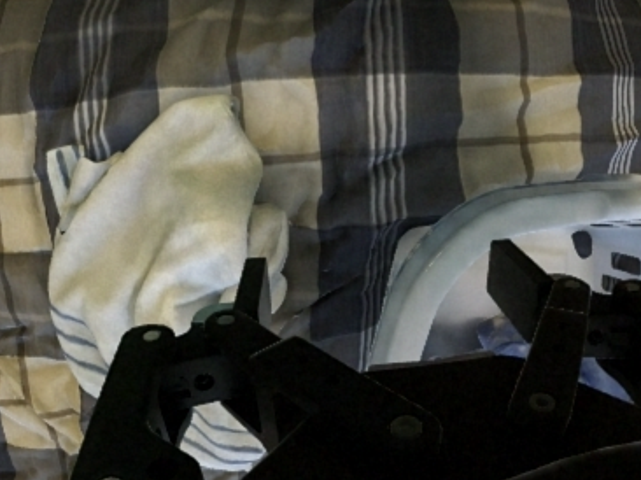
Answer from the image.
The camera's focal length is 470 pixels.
Query: Is pixel column 251, row 170 within a radius of 30 cm around the gripper fingertips? Return JSON.
Result: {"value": true}
